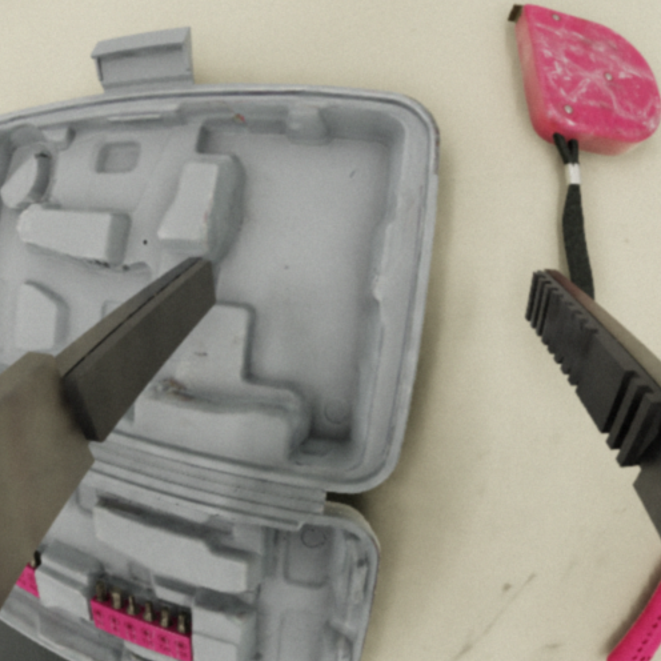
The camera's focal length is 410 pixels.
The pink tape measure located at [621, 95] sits 4.2 inches from the camera.
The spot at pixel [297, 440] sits 4.9 inches from the camera.
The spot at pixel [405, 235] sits 4.4 inches from the camera.
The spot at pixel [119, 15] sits 5.6 inches from the camera.
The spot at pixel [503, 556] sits 5.1 inches from the camera.
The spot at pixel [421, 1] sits 5.1 inches from the camera.
